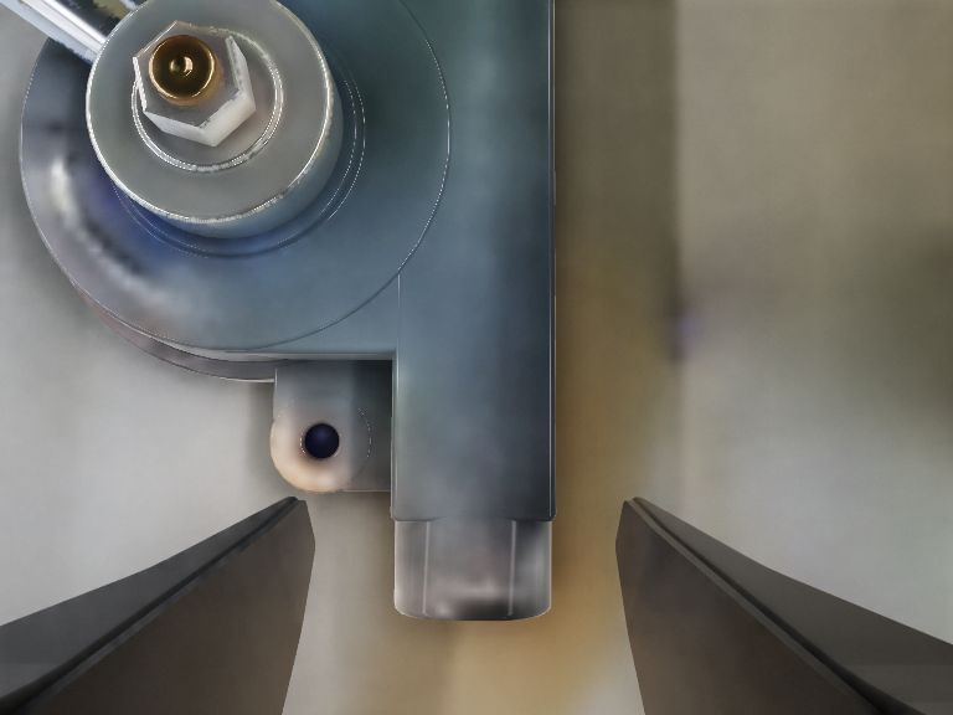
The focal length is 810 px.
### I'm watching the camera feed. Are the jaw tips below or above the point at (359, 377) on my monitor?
Below

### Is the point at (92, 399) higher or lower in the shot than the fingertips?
Higher

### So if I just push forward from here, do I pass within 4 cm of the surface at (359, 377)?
Yes

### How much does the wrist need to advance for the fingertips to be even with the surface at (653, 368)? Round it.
About 4 cm

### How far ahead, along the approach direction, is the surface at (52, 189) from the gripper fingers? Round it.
About 4 cm

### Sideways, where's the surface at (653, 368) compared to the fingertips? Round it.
3 cm right

